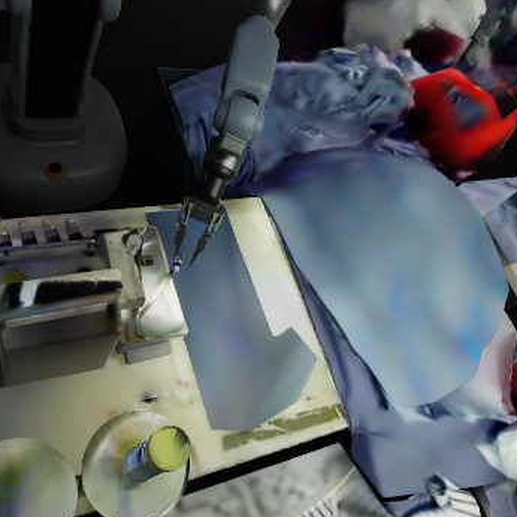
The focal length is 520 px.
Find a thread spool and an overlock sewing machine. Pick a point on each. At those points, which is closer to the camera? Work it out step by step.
Thread spool: pixel (154, 456), depth ≈ 56.0 cm
Overlock sewing machine: pixel (75, 287), depth ≈ 70.6 cm
Comparison: 56.0 < 70.6
Answer: thread spool
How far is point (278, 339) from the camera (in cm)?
113.0
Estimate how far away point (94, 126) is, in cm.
185.9
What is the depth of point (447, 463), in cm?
110.1
